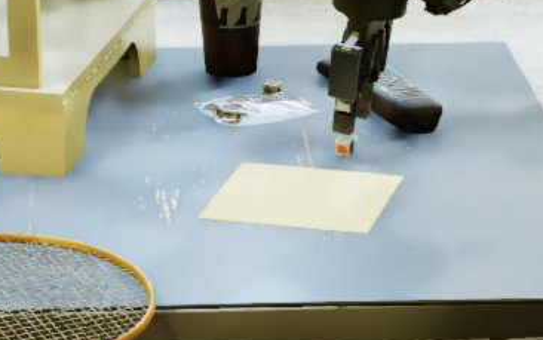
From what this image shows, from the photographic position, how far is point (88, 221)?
2.383 m

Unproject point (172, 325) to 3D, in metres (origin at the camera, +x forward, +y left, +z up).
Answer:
(2.187, 0.086, -0.136)

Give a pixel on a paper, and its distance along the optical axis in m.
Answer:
(291, 190), 2.460 m

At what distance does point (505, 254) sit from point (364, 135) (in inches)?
14.31

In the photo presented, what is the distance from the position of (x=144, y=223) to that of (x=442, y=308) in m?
0.332

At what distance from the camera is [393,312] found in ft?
7.212

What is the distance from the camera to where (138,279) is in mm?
2225

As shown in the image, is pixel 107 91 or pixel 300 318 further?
pixel 107 91

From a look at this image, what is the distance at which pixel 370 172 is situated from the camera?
99.04 inches

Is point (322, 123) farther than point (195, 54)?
No

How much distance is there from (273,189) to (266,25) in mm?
1979

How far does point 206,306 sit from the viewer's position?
86.18 inches

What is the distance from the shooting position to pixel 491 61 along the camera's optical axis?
2.882 meters

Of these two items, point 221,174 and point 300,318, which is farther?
point 221,174

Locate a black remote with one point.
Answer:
[414, 103]

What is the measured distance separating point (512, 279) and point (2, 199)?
1.713ft

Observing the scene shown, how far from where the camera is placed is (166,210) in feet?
7.919

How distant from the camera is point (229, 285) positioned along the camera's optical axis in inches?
87.80

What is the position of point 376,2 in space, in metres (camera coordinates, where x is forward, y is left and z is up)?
(2.468, -0.103, 0.165)
